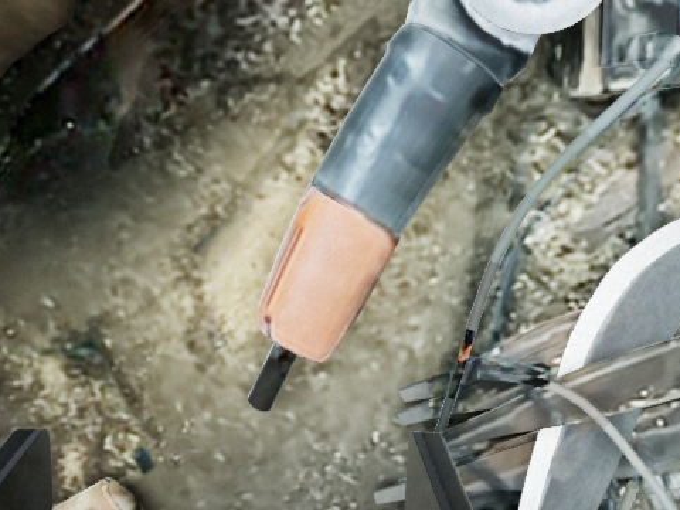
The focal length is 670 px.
Q: What depth would a depth sensor at the camera report for the grey cord @ (x=506, y=237)? Answer in a sentence.
A: The camera is 360 millimetres from the grey cord @ (x=506, y=237).
Q: Depth of the grey machete blade @ (x=655, y=309) from the viewer? Answer in a sentence.
A: That's 403 millimetres.
Q: Guess how far the loose cord @ (x=580, y=401) is from the lens. Answer in a sentence.
A: It's 380 millimetres away.
Q: How far is it from the grey cord @ (x=506, y=237) over to the grey machete blade @ (x=655, y=309)? Tell me briefly.
A: Around 114 millimetres.
Q: Let me know the depth of point (x=55, y=506). Answer in a sentence.
A: The camera is 387 millimetres from point (x=55, y=506).
Q: What's the camera depth reading for point (x=264, y=65)? Answer in a sentence.
A: It's roughly 366 millimetres from the lens.
Q: Find the distance between point (x=462, y=340) and the camera. Answer in a sentence.
A: It's 390 millimetres away.
